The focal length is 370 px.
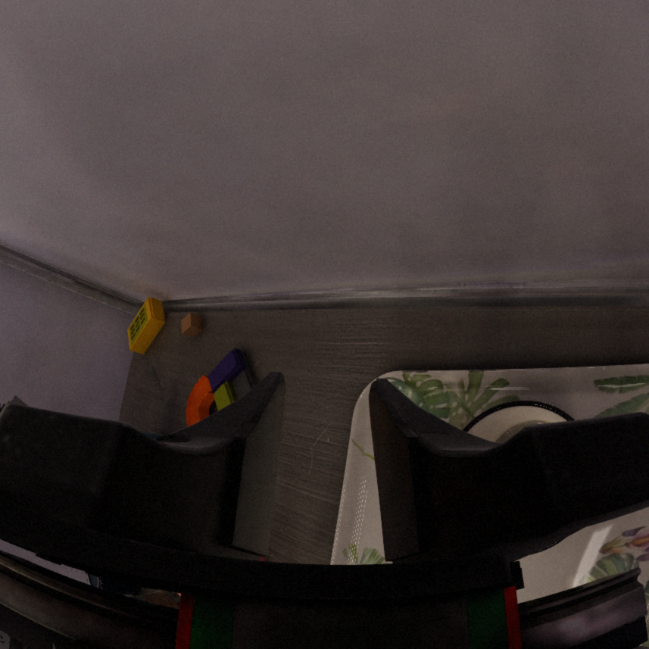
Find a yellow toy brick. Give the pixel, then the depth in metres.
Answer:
[153,313], 0.665 metres

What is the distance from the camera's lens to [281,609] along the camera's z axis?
2.3 cm

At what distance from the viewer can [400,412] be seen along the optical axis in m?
0.102

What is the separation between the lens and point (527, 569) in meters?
0.218

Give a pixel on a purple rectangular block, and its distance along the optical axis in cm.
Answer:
(226,367), 48.0 cm

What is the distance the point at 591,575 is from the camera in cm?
18.5

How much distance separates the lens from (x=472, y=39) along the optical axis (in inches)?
4.49

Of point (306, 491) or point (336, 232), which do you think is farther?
point (306, 491)

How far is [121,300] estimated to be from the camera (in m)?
0.786

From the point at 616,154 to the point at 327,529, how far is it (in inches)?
15.65

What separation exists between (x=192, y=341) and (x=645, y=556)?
0.649 m

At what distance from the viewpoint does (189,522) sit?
0.050 m

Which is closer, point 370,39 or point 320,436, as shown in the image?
point 370,39

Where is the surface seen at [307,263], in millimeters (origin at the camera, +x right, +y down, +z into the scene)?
(-18, -67, 404)

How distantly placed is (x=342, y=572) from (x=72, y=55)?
25.4 cm

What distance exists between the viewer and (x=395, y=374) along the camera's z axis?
0.335 m

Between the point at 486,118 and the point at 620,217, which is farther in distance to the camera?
the point at 620,217

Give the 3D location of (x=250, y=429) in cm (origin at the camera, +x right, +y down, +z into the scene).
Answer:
(-1.8, 2.5, 8.5)

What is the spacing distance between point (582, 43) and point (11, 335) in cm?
92.1
